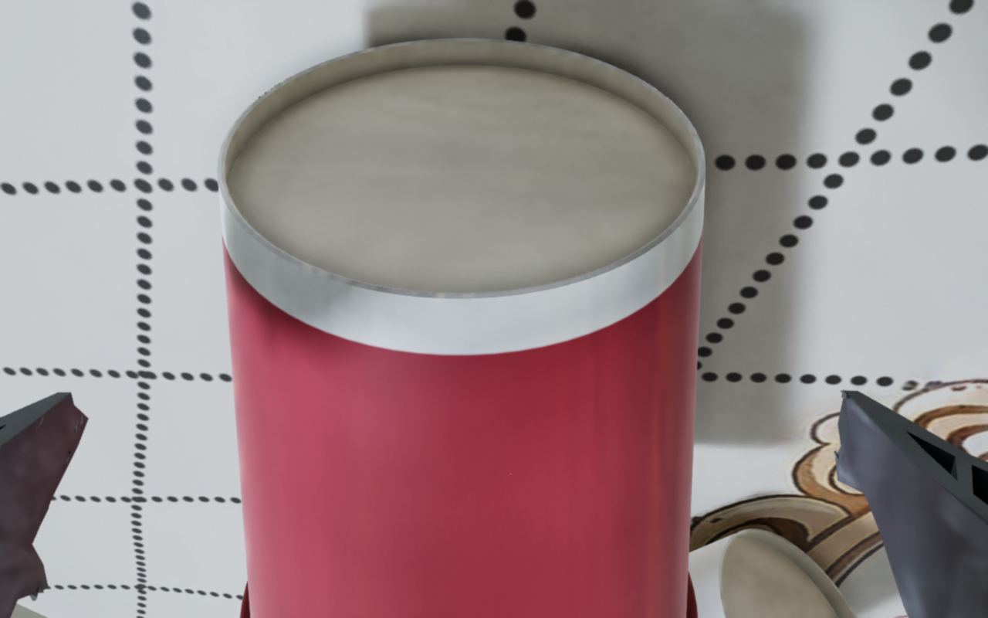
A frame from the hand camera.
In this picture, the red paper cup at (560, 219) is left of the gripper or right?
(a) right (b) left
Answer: a
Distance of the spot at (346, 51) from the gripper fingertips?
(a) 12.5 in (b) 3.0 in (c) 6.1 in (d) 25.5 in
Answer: b
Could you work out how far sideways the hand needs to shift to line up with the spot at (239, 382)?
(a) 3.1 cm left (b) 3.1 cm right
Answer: a
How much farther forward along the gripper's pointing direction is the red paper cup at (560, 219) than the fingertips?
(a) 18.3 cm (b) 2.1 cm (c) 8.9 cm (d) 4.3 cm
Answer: b
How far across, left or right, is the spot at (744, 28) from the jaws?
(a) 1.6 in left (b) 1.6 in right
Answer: b
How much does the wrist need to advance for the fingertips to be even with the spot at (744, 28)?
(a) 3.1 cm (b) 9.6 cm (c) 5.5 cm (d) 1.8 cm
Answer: c
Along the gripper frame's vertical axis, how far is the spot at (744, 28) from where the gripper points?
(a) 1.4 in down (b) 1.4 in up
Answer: b
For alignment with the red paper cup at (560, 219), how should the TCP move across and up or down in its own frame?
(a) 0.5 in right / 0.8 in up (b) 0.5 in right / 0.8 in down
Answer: a
